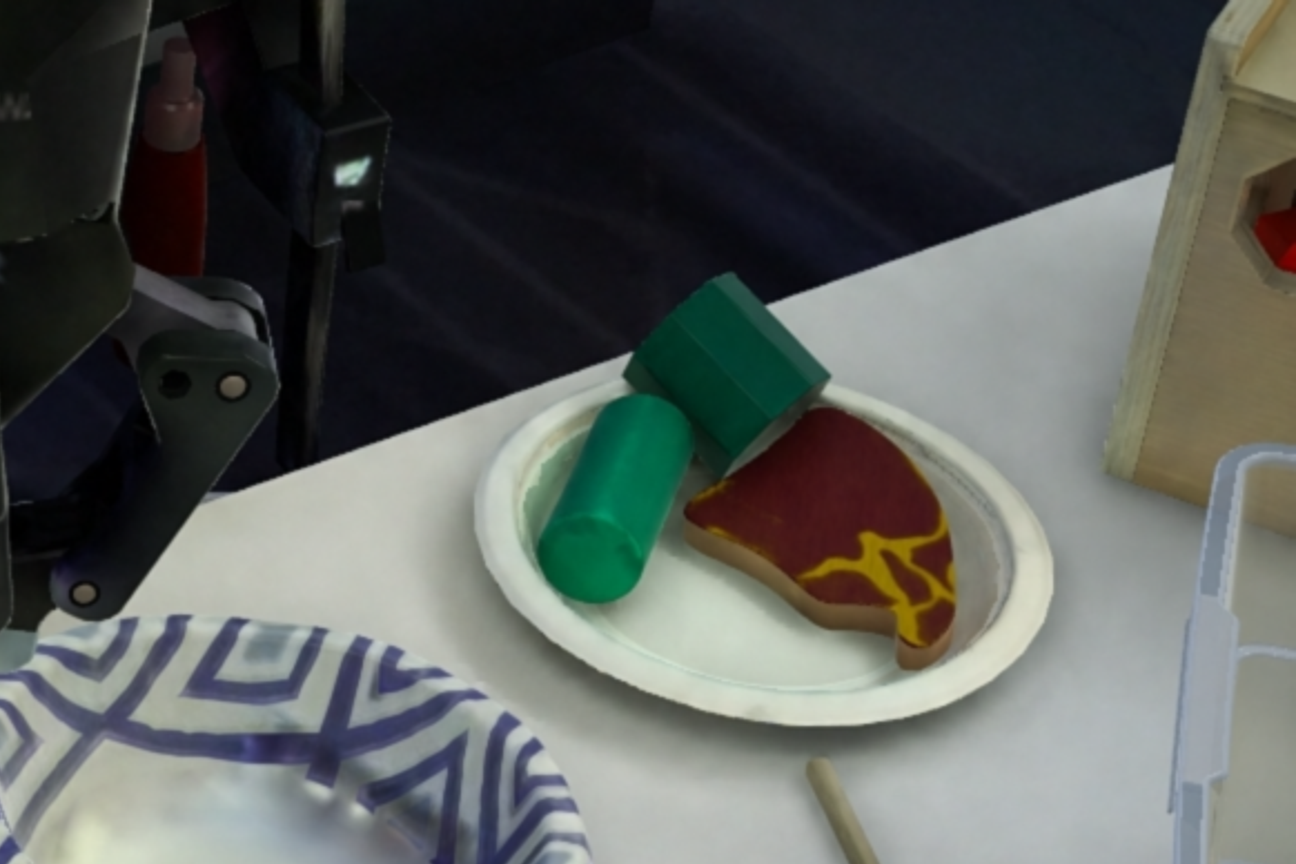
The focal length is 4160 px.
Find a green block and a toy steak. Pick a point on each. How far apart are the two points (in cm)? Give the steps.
Green block: pixel (595, 508), depth ≈ 106.7 cm
Toy steak: pixel (780, 522), depth ≈ 109.8 cm
Difference in the image plane ≈ 5.2 cm
Depth difference = 109.8 − 106.7 = 3.1 cm
Total distance = √(difference in the image plane² + depth difference²) = √(5.2² + 3.1²) = 6.1 cm
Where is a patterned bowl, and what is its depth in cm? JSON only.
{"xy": [90, 762], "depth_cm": 100.1}
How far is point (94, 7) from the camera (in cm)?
63.9
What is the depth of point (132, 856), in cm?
99.0
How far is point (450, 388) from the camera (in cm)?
245.8
